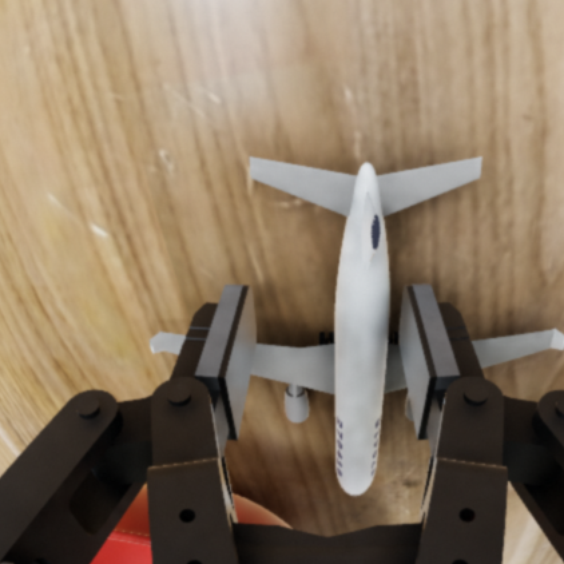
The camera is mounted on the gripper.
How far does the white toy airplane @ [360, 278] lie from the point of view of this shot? Around 0.121 metres.
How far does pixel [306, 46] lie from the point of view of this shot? Around 0.112 metres.
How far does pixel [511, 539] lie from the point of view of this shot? Around 0.248 metres.
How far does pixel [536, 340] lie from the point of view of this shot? Around 0.139 metres.
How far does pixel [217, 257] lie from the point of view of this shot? Around 0.150 metres.
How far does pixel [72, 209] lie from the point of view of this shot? Around 0.146 metres.
